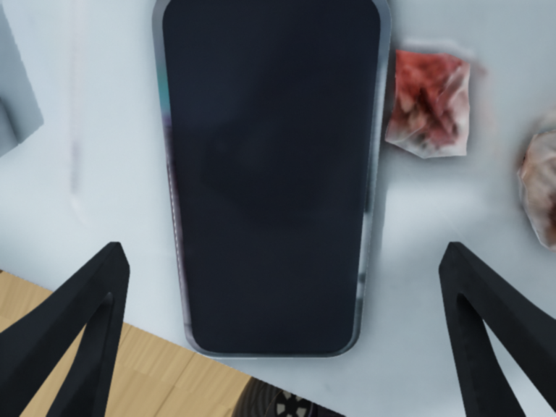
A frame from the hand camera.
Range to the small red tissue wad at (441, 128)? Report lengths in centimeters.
15.2 centimeters

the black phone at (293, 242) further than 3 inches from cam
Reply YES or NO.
YES

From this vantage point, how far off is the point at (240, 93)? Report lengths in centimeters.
14.7 centimeters

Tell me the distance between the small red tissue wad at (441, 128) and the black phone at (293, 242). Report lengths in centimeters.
6.8 centimeters

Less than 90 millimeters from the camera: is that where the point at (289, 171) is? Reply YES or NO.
NO

